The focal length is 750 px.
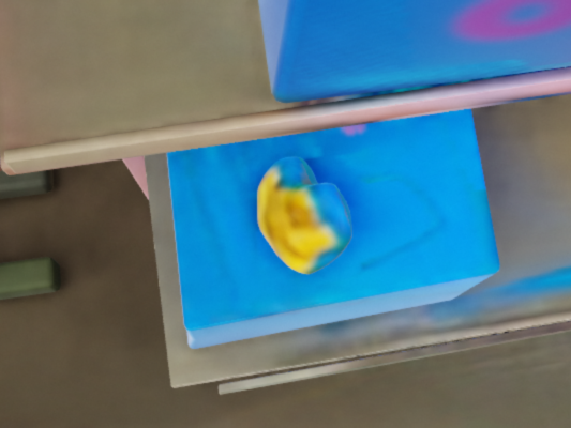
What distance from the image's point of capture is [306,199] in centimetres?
55.2

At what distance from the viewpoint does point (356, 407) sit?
916mm

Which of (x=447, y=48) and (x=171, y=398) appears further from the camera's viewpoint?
(x=171, y=398)

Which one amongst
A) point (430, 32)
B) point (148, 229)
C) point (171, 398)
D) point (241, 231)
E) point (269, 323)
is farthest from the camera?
point (148, 229)

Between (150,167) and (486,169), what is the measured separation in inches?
13.85

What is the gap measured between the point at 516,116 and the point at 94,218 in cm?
54.5

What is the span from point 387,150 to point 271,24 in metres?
0.309

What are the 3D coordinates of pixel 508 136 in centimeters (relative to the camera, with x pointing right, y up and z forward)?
(23.7, 8.3, 79.8)

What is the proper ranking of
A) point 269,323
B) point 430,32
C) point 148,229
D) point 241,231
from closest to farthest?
point 430,32, point 241,231, point 269,323, point 148,229

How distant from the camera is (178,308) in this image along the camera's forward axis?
74.2 cm

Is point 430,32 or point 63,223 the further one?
point 63,223

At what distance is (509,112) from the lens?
0.806 meters

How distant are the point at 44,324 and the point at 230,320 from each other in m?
0.446

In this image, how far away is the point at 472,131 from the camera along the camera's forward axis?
0.617 m

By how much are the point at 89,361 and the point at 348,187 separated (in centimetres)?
48.4

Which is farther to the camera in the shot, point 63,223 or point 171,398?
point 63,223

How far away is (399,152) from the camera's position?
615 mm

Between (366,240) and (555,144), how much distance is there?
30.9 centimetres

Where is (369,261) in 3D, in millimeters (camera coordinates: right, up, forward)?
(67, -38, 598)

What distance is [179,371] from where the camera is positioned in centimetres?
72.3

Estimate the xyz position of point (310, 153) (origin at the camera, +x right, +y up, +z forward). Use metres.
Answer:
(0.020, 0.050, 0.618)

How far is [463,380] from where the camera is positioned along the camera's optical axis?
3.030 feet

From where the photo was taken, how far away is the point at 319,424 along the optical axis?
910mm
